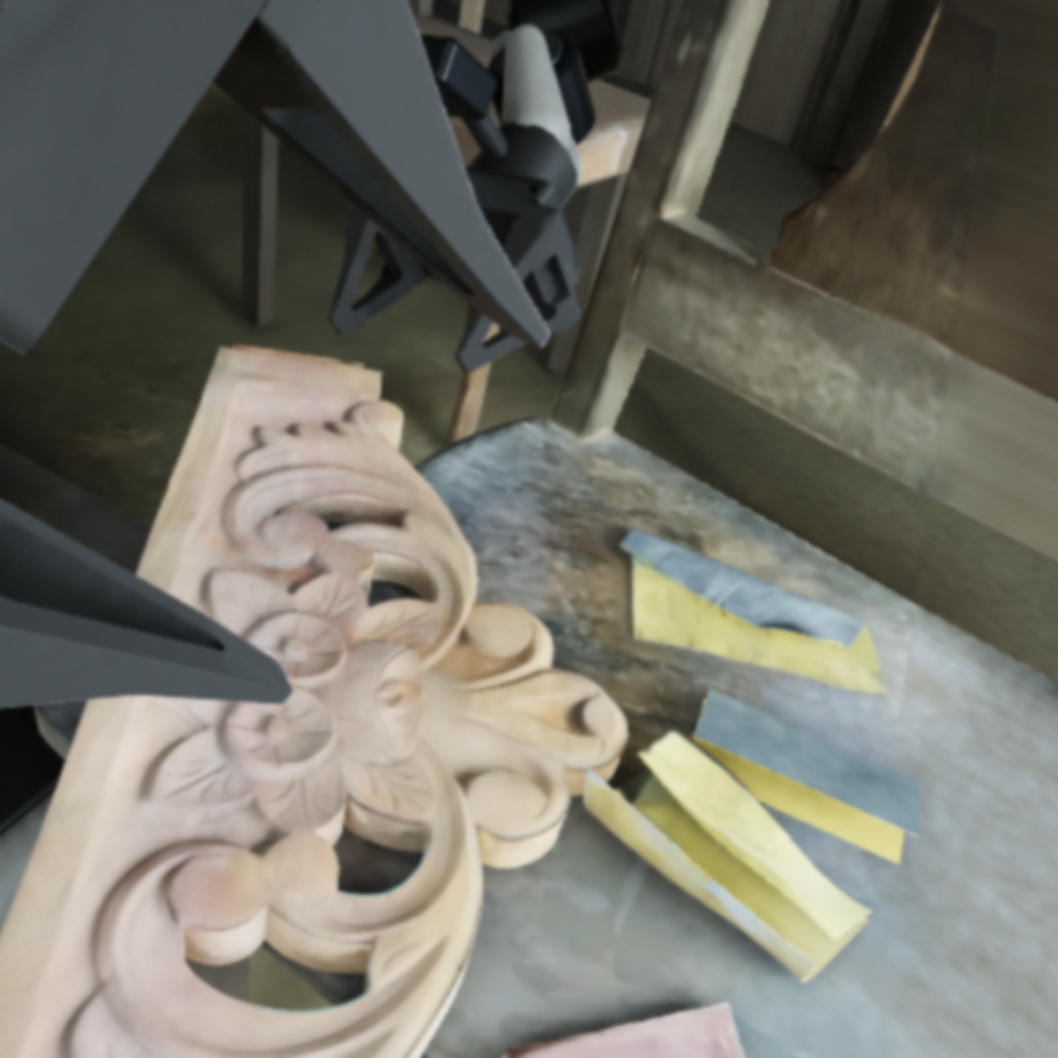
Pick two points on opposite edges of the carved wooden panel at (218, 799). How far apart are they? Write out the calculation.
True size ≈ 17.9 cm
Edge pixels: (71, 744), (482, 899)
Size in pixels = sqrt((482 - 71)^2 + (899 - 744)^2) = 439 px
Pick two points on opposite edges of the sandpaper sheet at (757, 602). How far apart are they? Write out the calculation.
True size ≈ 14.8 cm
Edge pixels: (619, 545), (853, 642)
Size in pixels = sqrt((853 - 619)^2 + (642 - 545)^2) = 253 px
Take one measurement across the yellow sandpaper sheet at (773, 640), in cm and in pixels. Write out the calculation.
True size ≈ 14.9 cm
Edge pixels: (632, 597), (882, 673)
Size in pixels = sqrt((882 - 632)^2 + (673 - 597)^2) = 261 px
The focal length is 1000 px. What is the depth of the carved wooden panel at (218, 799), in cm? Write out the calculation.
Distance from the camera = focal length * true size / size in pixels = 1000 * 17.9 / 439 = 40.8 cm
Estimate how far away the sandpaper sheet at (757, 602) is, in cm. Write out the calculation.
Distance from the camera = focal length * true size / size in pixels = 1000 * 14.8 / 253 = 58.5 cm
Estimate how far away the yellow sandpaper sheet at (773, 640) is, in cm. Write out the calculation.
Distance from the camera = focal length * true size / size in pixels = 1000 * 14.9 / 261 = 57.1 cm
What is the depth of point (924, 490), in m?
0.574
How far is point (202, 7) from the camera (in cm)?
12.2
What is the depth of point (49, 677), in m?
0.154
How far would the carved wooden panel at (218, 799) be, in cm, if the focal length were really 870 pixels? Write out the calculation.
Distance from the camera = focal length * true size / size in pixels = 870 * 17.9 / 439 = 35.5 cm
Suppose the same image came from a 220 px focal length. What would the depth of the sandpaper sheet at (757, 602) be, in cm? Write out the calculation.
Distance from the camera = focal length * true size / size in pixels = 220 * 14.8 / 253 = 12.9 cm
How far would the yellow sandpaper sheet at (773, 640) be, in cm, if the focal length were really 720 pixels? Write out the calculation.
Distance from the camera = focal length * true size / size in pixels = 720 * 14.9 / 261 = 41.1 cm
